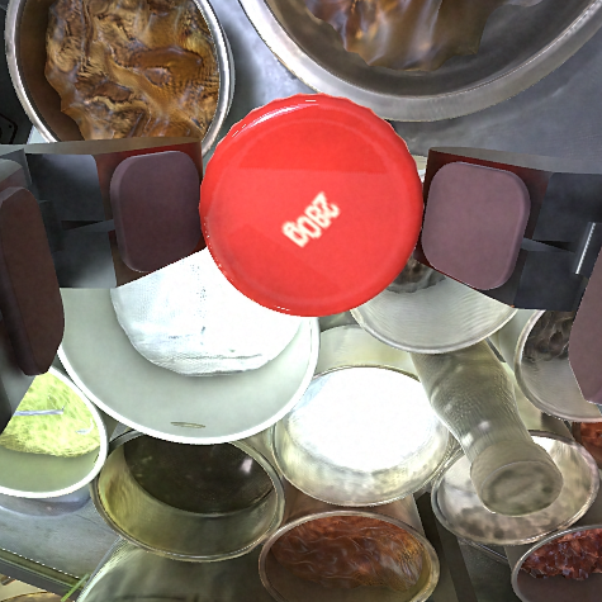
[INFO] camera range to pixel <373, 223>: 12.6 cm
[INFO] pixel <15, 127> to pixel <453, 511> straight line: 99.4 cm
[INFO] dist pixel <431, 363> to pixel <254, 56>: 25.7 cm
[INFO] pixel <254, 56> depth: 32.1 cm
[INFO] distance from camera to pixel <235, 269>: 13.3 cm
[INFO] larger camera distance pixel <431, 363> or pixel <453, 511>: Pixel <453, 511>
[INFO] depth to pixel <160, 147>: 11.3 cm
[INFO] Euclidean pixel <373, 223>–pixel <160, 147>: 6.2 cm
